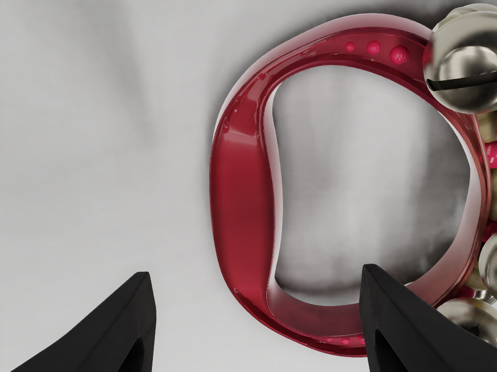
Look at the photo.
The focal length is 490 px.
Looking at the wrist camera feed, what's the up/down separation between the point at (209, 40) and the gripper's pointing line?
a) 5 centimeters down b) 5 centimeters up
b
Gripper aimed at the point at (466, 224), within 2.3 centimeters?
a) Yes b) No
b
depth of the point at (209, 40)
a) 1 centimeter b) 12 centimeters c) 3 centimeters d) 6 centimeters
b
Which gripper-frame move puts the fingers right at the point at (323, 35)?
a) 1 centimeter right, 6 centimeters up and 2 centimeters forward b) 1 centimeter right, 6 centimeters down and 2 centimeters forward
a
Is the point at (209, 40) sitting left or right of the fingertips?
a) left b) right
a
